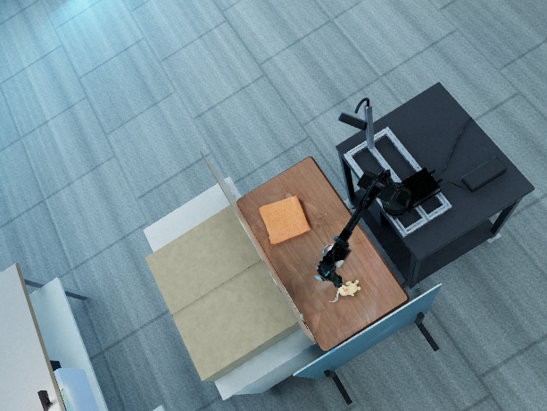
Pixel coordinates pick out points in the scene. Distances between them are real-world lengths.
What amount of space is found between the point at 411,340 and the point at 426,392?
0.222m

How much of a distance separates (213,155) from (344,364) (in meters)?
1.309

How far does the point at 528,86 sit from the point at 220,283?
6.171 feet

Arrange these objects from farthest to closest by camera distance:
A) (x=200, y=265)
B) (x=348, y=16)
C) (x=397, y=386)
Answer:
(x=348, y=16) → (x=397, y=386) → (x=200, y=265)

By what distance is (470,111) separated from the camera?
2527 millimetres

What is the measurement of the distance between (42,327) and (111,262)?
0.539 meters

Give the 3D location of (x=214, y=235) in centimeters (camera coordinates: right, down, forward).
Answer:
(-21.6, 11.0, 181.1)

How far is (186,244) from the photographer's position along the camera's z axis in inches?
71.76

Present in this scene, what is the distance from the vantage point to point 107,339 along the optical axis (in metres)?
2.539

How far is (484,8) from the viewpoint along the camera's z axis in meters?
2.709

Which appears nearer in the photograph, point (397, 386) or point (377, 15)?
point (397, 386)

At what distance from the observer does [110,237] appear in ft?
8.986

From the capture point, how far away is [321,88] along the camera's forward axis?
9.065 feet

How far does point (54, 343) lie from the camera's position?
2.192 metres

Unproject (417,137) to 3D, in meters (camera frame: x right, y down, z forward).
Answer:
(0.530, -0.252, 1.822)

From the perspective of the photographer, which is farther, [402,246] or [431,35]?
[431,35]

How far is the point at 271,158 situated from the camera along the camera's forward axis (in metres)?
2.684
